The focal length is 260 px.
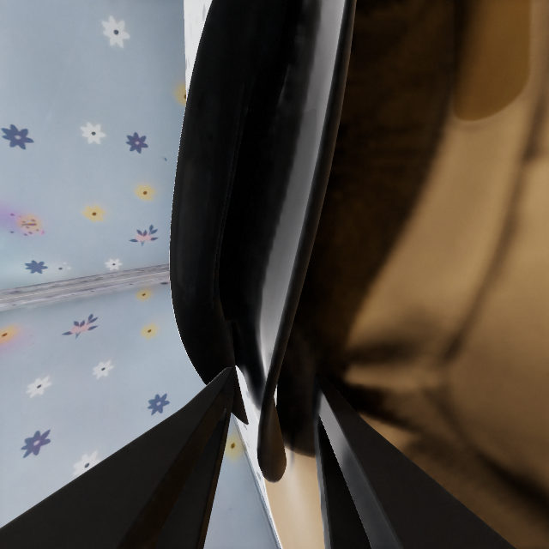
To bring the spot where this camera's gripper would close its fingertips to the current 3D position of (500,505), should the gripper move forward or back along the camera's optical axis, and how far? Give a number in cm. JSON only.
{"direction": "back", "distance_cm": 5.0}

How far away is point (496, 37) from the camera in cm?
6.2

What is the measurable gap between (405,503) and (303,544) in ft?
0.471

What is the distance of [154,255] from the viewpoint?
701mm

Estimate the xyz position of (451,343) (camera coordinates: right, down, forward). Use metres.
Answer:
(0.043, 0.017, 0.063)

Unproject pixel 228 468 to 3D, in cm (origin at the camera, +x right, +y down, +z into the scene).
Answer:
(-7.7, 32.4, 43.5)

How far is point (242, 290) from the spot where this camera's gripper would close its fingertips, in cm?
7.4

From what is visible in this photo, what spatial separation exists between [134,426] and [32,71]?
599 mm

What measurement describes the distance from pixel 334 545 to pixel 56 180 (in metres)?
0.664

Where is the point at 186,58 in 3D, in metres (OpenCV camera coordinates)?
(-0.136, -0.333, 0.402)

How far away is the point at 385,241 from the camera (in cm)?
7.7

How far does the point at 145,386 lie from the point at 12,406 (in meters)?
0.215

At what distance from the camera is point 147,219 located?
24.76 inches

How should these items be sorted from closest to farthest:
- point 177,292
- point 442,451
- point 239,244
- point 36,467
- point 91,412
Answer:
point 442,451
point 177,292
point 239,244
point 36,467
point 91,412

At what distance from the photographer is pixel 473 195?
0.063 metres

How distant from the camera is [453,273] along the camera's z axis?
6.4cm

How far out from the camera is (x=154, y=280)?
712 millimetres

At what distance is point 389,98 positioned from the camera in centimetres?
8.9

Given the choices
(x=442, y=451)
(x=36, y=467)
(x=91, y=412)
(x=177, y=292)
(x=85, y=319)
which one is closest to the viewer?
(x=442, y=451)

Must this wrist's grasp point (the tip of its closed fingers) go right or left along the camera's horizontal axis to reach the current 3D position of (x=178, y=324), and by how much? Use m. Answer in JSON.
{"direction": "left", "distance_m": 0.039}

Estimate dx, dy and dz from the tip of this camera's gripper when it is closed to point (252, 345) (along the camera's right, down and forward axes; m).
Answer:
(-0.015, 0.005, 0.073)

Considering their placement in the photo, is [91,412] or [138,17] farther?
[91,412]

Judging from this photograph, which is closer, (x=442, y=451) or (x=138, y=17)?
(x=442, y=451)

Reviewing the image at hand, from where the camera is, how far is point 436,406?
0.066 metres

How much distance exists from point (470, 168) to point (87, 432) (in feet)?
1.998

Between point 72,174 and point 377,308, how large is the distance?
2.093 ft

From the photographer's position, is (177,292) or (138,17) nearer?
(177,292)
